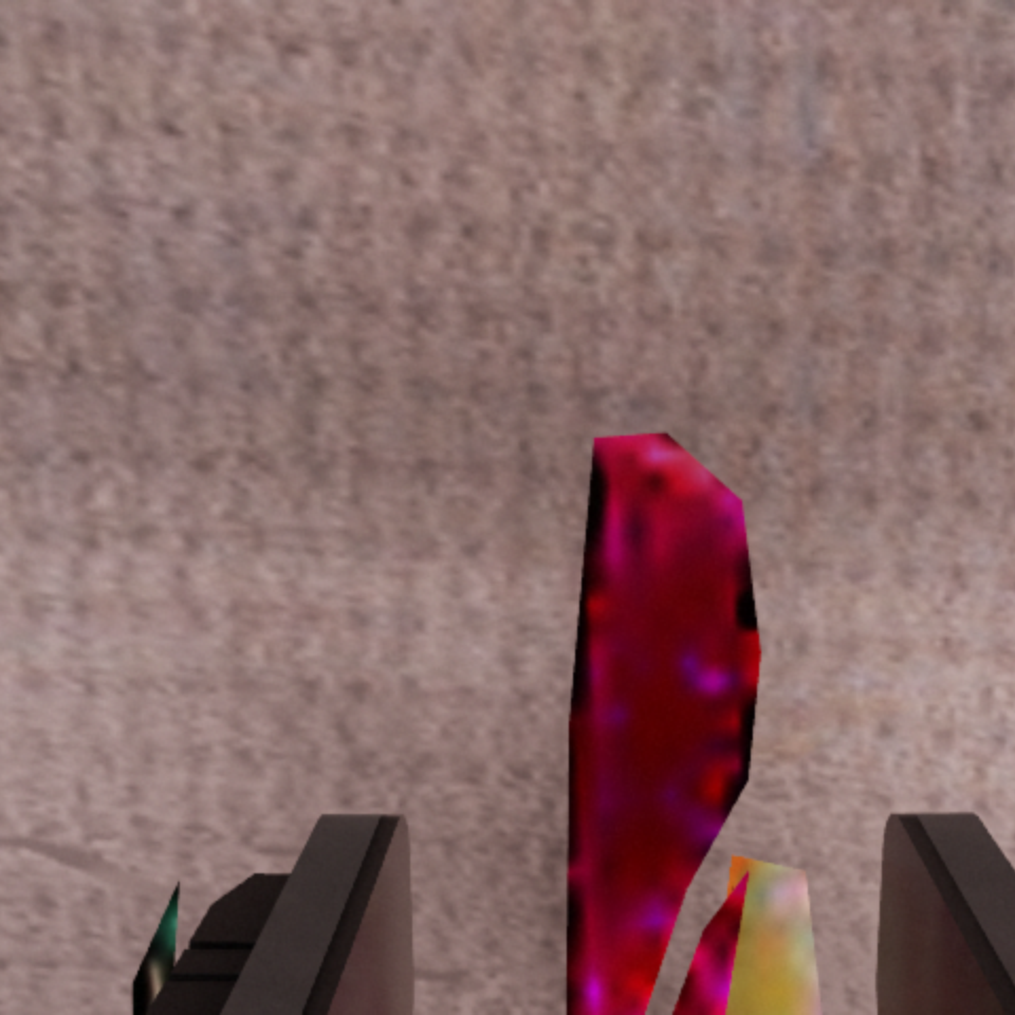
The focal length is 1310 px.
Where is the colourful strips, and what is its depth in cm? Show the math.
Pixel: (643, 838)
Edges: (569, 720), (752, 736)
Apparent span = sqrt((752 - 569)^2 + (736 - 720)^2) = 184 px
Physical span ≈ 1.6 cm
Depth = focal length * physical span / apparent span = 1310 * 1.6 / 184 = 11.4 cm
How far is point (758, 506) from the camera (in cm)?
18.4
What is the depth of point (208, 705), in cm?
19.0
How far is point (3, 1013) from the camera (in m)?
0.201
